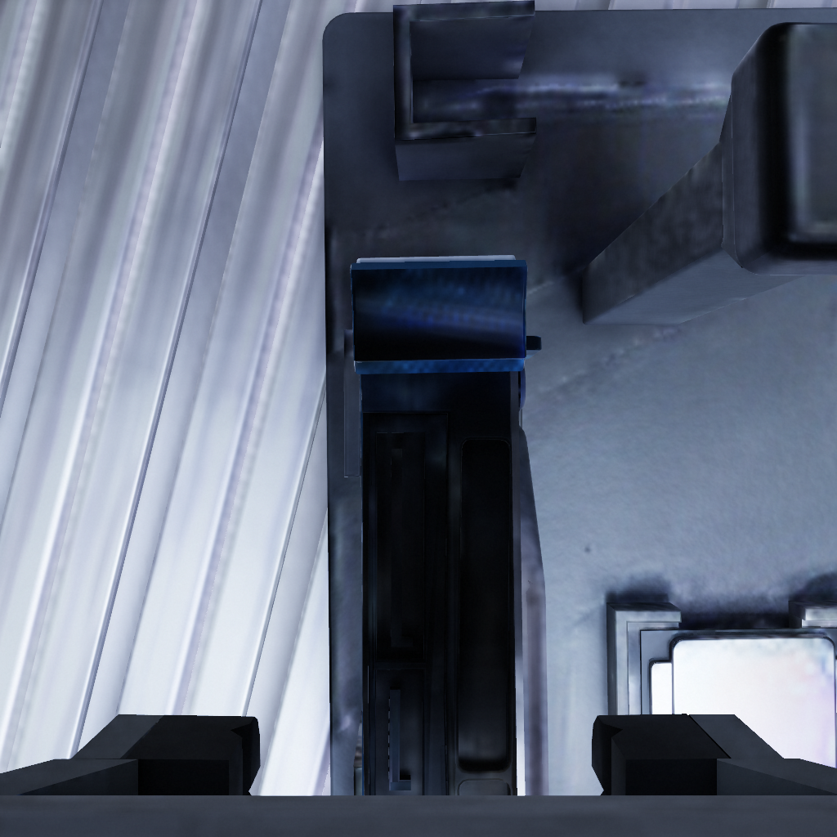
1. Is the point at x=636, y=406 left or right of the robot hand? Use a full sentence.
Relative to my fingers, the point at x=636, y=406 is on my right.
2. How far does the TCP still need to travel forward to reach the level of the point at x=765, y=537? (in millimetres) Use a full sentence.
The remaining forward travel before the fingers are even with the point at x=765, y=537 is 140 mm.
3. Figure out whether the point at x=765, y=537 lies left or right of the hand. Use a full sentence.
Measured against the claw, the point at x=765, y=537 lies right.
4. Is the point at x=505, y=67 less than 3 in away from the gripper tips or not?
no
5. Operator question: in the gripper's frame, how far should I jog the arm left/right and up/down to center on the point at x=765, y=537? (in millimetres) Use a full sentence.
To line the gripper up with the point at x=765, y=537 in its own frame, it should move 86 mm right and 11 mm up.
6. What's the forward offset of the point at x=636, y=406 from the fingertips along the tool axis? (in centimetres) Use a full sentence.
Measured along the approach axis, the fingertips are short of the point at x=636, y=406 by 14.0 cm.
